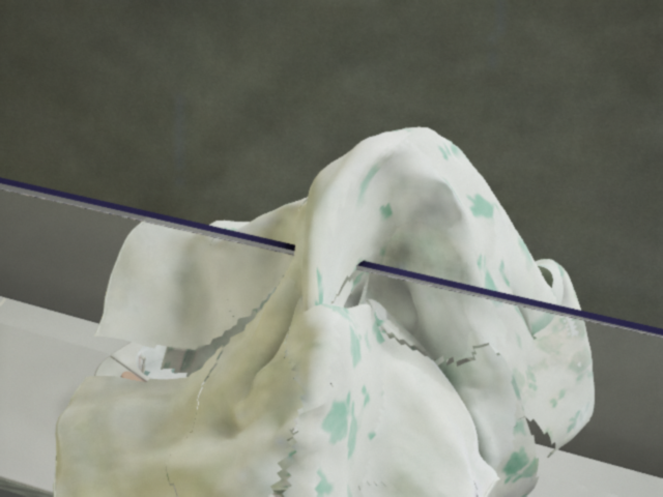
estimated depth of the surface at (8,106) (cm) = 107.3
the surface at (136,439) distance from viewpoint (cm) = 57.9
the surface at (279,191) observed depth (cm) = 104.2
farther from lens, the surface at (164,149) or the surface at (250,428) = surface at (164,149)
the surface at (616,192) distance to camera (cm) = 96.2
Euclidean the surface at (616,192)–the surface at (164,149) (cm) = 28.1
